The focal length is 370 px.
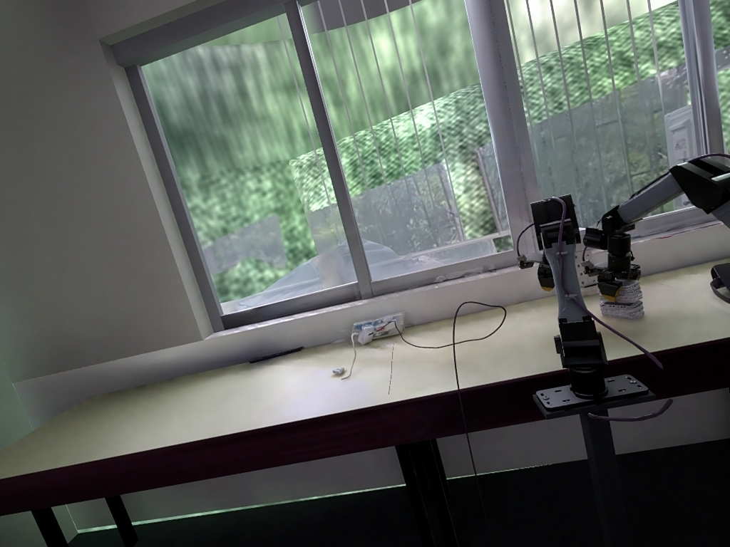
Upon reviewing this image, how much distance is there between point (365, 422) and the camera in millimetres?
1020

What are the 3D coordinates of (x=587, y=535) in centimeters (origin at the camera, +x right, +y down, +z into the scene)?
(77.1, 90.6, 126.8)

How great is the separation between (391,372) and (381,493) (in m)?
0.88

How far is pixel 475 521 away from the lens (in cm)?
143.8

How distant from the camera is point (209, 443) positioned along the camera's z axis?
3.554 ft

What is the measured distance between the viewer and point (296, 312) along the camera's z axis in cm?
172.8

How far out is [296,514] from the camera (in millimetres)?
1722

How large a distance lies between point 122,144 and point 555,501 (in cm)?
229.7

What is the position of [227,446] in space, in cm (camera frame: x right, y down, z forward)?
(-40.4, 50.9, 107.9)

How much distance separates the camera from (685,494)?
51.82 inches

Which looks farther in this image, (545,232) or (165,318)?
(165,318)

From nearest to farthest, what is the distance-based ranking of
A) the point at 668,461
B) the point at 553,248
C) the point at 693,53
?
the point at 553,248, the point at 693,53, the point at 668,461

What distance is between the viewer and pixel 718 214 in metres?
0.80

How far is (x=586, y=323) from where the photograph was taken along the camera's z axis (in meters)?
0.76

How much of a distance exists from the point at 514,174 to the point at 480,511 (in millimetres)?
1363

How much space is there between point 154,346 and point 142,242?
1.623ft

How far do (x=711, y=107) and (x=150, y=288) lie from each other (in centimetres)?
238.1

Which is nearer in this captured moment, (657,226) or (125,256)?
(657,226)

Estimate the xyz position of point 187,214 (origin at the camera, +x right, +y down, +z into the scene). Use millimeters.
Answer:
(-828, -275, 1714)

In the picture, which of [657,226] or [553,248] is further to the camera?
[657,226]

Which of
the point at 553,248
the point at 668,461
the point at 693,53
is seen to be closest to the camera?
the point at 553,248

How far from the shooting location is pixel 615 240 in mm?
1064

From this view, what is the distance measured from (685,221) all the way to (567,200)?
3.094ft
